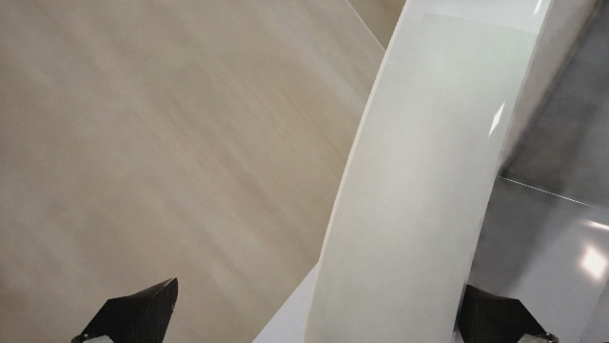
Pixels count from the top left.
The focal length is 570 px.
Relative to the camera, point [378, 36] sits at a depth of 1011 millimetres.
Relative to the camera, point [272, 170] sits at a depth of 858 millimetres.
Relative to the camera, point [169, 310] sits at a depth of 184 millimetres.
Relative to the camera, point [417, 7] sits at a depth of 168 millimetres.
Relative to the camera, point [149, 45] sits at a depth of 799 millimetres.
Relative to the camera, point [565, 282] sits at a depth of 530 millimetres.
